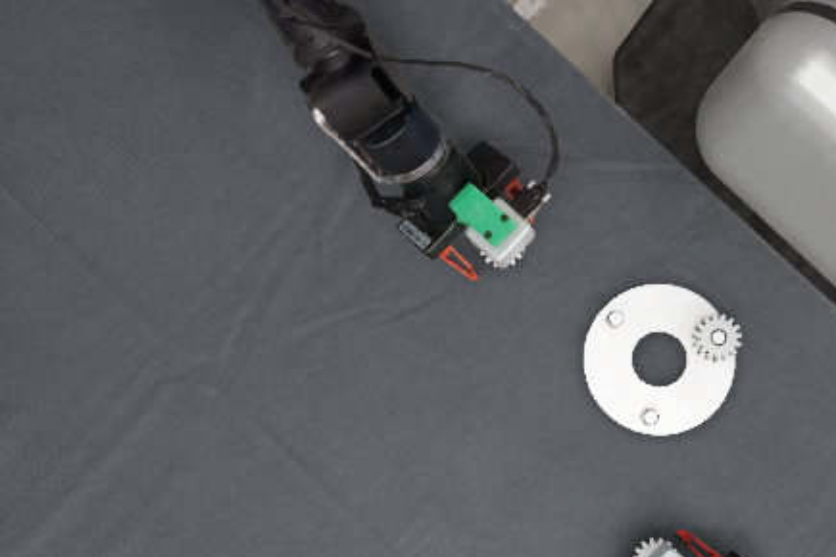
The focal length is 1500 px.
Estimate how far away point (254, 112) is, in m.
1.39
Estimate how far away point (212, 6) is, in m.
1.40
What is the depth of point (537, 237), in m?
1.38
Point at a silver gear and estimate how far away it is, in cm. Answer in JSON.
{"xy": [715, 319], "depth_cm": 133.6}
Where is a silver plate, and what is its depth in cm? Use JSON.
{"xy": [623, 406], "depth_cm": 135.5}
